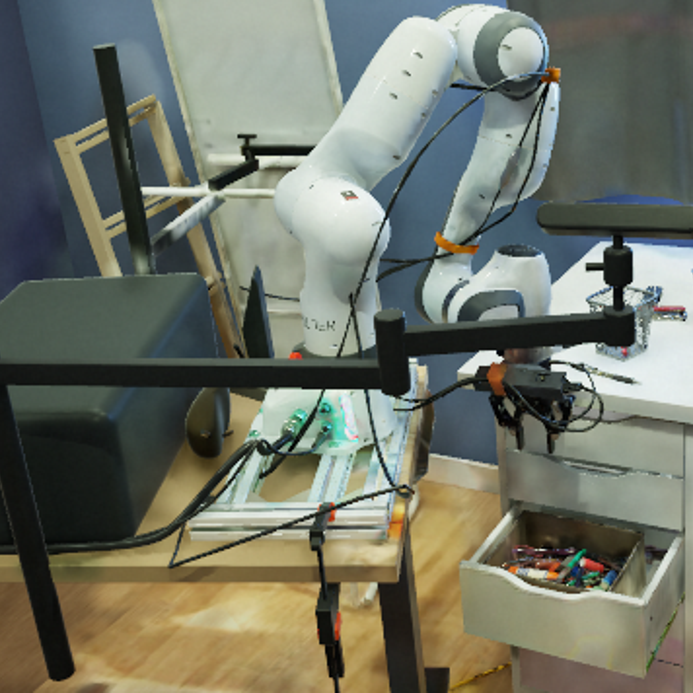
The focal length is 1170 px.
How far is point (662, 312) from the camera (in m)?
2.23
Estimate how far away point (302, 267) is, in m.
2.91
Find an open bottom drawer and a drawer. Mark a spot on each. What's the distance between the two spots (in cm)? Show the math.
Open bottom drawer: pixel (618, 625), depth ≈ 188.7 cm
Drawer: pixel (633, 491), depth ≈ 203.8 cm
Difference across the image ≈ 20.8 cm
Depth difference = 203.8 - 188.7 = 15.1 cm
Straight-line distance = √(difference across the image² + depth difference²) = √(20.8² + 15.1²) = 25.7 cm
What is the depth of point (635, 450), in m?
2.01
